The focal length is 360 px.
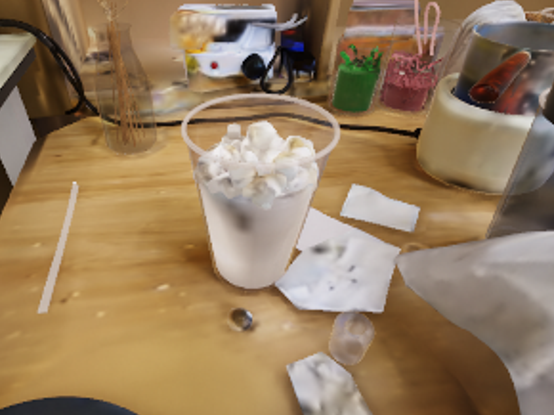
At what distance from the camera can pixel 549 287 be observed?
18.8 cm

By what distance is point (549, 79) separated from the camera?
344mm

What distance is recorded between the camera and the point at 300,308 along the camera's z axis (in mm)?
262

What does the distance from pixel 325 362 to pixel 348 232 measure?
0.404ft

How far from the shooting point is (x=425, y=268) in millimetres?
243

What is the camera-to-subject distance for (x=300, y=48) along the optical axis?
548mm

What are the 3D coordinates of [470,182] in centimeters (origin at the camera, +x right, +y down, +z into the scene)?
(17.5, -2.3, 39.1)

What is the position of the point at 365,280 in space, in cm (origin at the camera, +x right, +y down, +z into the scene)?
(5.7, 5.4, 28.2)

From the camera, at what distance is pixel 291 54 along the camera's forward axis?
537 millimetres

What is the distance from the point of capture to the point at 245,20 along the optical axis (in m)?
0.477

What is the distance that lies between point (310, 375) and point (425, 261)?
100 millimetres

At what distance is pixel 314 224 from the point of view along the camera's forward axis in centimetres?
33.7
